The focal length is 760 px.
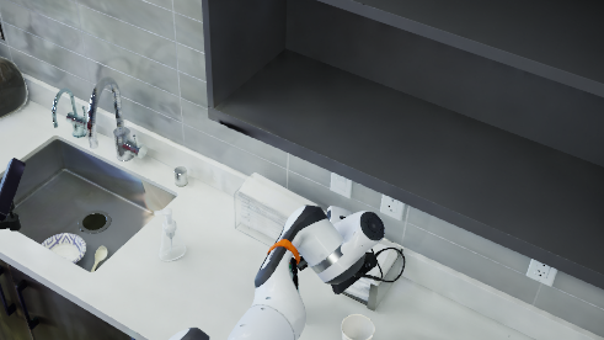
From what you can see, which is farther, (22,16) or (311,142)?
(22,16)

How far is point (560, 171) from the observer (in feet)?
5.548

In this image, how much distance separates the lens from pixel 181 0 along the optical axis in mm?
2148

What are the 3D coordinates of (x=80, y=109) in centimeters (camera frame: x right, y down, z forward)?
(-79.0, -21.7, 270.7)

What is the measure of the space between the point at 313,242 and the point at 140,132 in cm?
116.8

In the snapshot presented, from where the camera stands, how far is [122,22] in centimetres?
234.2

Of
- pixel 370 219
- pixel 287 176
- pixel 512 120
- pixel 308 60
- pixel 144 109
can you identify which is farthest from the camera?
pixel 144 109

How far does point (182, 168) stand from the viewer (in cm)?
252.3

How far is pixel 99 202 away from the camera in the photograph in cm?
270.2

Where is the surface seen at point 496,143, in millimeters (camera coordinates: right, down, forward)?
(449, -61, 1757)

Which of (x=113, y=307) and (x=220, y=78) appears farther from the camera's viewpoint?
(x=113, y=307)

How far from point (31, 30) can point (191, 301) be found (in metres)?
1.149

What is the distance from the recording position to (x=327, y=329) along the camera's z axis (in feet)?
6.987

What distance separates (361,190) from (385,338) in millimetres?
421

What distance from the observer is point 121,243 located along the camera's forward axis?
8.407ft

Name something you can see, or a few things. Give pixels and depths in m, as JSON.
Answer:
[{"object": "grey napkin holder", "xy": [383, 290], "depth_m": 2.176}, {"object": "white patterned paper cup", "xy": [363, 328], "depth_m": 2.050}, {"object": "clear soap pump bottle", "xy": [169, 240], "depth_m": 2.249}]

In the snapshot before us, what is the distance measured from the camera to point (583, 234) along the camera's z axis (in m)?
1.549

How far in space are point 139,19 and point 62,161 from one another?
77.4cm
